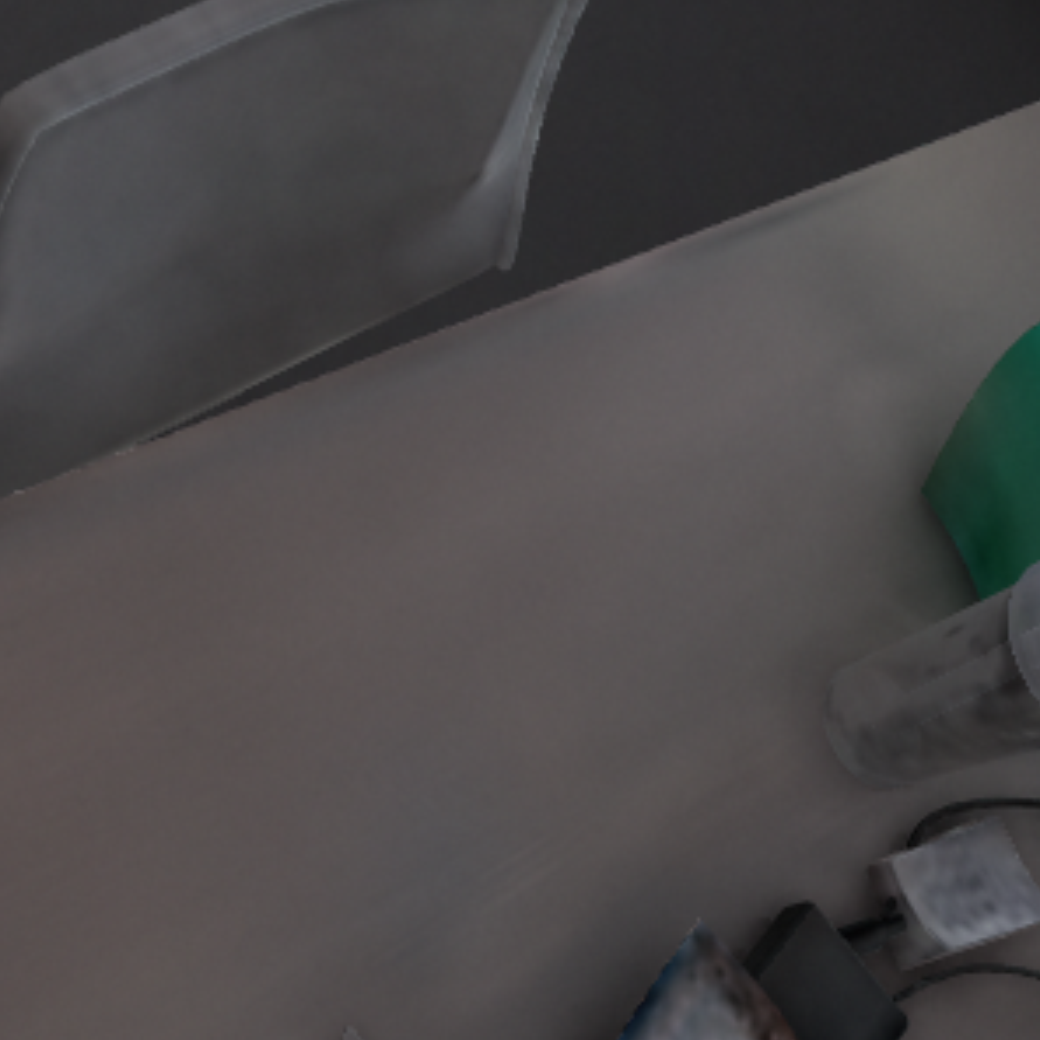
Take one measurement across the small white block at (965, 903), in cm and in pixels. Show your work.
Physical size ≈ 6.1 cm
Opposite edges: (942, 833), (979, 945)
Apparent size = √((979 - 942)² + (945 - 833)²) = 118 px
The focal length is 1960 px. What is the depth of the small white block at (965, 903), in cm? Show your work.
Depth = focal length × physical size / apparent size = 1960 × 6.1 / 118 = 101.3 cm
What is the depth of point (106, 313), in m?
1.055
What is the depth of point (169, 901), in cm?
90.0
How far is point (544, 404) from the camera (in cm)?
111.7
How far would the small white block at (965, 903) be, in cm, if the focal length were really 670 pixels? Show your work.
Depth = focal length × physical size / apparent size = 670 × 6.1 / 118 = 34.6 cm
